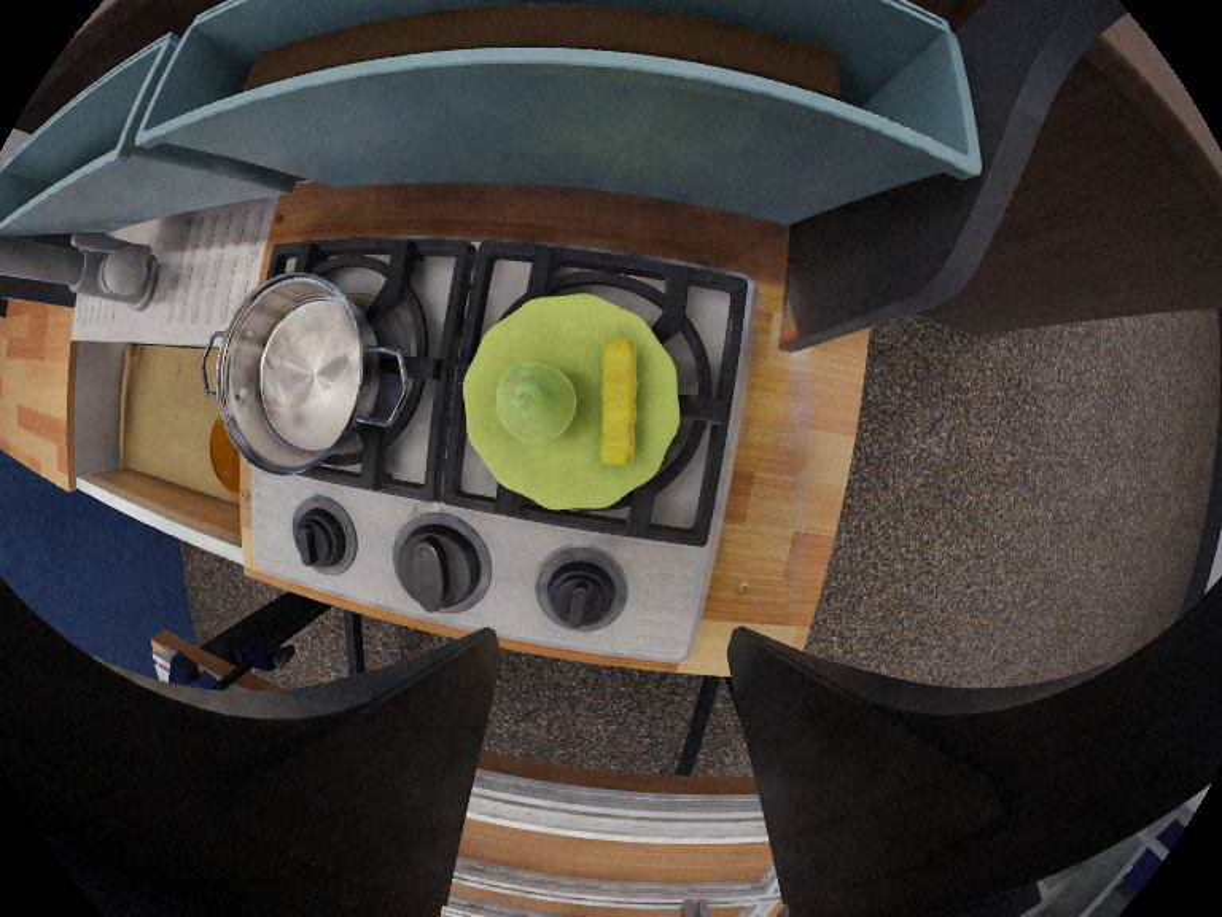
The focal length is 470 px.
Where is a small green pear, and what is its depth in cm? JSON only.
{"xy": [541, 408], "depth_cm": 17.1}
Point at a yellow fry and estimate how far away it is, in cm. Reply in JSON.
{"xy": [614, 390], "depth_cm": 19.4}
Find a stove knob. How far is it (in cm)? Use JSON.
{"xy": [449, 581], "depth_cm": 23.2}
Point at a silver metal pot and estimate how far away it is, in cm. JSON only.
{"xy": [314, 351], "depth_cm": 20.9}
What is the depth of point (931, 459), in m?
0.773
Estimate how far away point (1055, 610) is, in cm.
81.5
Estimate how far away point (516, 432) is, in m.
0.183
